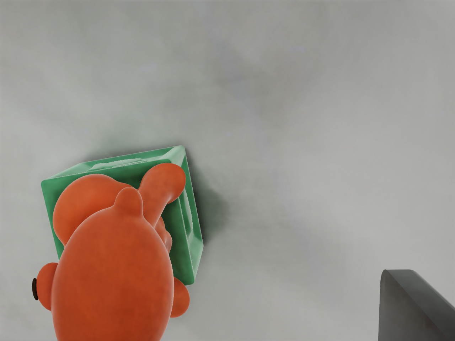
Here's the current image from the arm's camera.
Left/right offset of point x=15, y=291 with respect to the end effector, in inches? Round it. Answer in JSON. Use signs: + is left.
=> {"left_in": 4}
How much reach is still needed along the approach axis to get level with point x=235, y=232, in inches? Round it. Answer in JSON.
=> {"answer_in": 6}
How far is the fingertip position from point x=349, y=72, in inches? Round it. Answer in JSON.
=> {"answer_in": 7}
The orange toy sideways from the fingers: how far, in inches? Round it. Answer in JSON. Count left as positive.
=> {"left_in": 1}
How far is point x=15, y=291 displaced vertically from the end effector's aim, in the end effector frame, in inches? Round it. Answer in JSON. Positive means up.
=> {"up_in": -2}
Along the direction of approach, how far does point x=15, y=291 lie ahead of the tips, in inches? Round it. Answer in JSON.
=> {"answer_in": 6}
